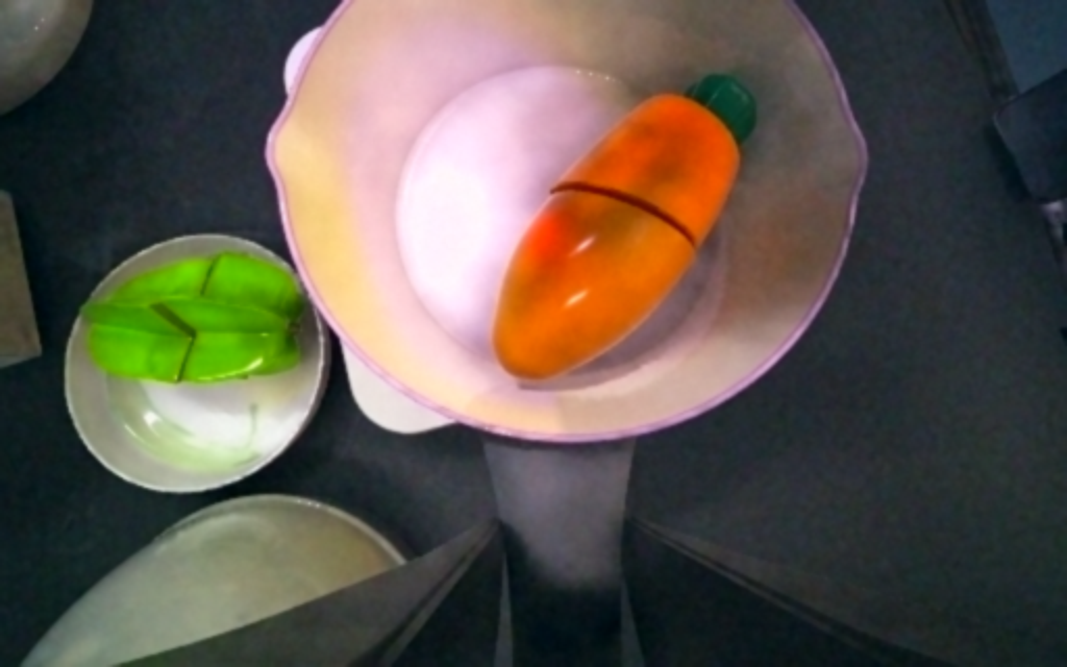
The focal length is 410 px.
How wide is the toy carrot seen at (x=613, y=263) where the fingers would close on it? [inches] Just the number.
1.7
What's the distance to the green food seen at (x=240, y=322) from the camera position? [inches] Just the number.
5.5
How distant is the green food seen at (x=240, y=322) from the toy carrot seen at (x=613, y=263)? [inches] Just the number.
5.1
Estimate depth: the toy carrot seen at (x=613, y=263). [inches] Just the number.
3.1
